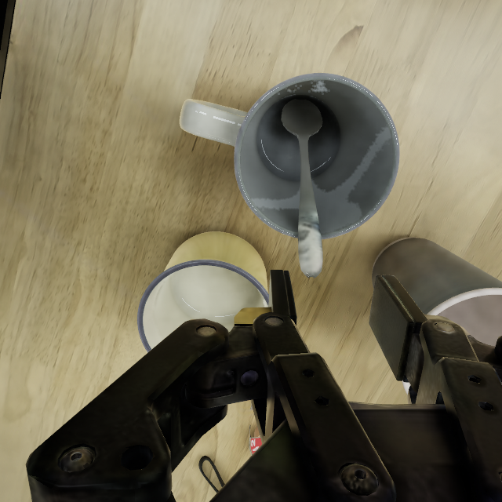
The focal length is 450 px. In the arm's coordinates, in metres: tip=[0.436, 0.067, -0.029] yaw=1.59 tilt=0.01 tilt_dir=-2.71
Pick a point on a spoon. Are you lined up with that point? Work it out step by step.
Spoon: pixel (305, 112)
Going straight down, the gripper lands at: (310, 241)
Gap right in the picture ≈ 0.004 m
Gap up in the picture ≈ 0.059 m
Picture right, in the arm's axes = (cos(yaw), sin(yaw)) = (cos(1.59), sin(1.59)) = (-0.019, 1.000)
Picture up, in the arm's axes = (-sin(yaw), cos(yaw)) = (-1.000, -0.019)
Move = gap right · picture right + gap up · picture up = 0.004 · (-0.019, 1.000) + 0.059 · (-1.000, -0.019) = (-0.059, 0.003) m
Target = tip + move = (0.436, 0.067) + (-0.059, 0.003) = (0.377, 0.070) m
Distance to move = √((-0.059)² + 0.003²) = 0.059 m
Lined up (within 0.02 m)? 0.059 ≥ 0.02, so no
